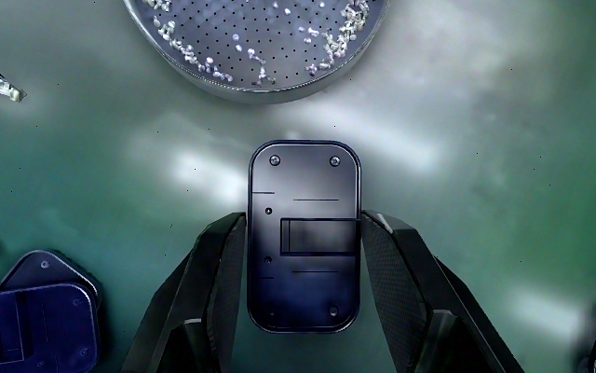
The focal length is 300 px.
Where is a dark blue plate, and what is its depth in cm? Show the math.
Location: (316, 290)
Opposite edges: (304, 139), (304, 333)
Size in the image = 333 − 139 = 194 px
Actual size ≈ 7.1 cm
Depth = focal length × actual size ÷ size in the image = 300 × 7.1 ÷ 194 = 11.0 cm
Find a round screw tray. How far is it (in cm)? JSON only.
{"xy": [250, 23], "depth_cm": 13.2}
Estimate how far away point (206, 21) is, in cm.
13.1
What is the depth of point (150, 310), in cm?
6.4
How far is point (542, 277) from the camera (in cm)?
14.8
